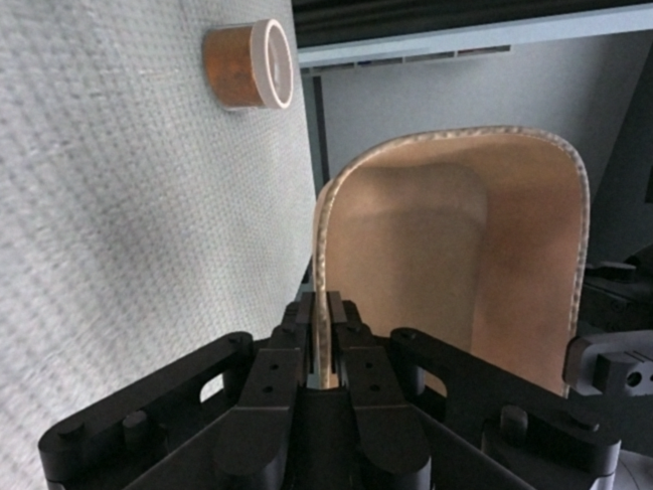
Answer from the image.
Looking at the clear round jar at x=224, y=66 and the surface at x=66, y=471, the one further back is the clear round jar at x=224, y=66.
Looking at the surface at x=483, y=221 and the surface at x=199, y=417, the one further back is the surface at x=483, y=221.
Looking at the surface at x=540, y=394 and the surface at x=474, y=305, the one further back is the surface at x=474, y=305.
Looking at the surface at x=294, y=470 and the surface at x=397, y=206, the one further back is the surface at x=397, y=206.
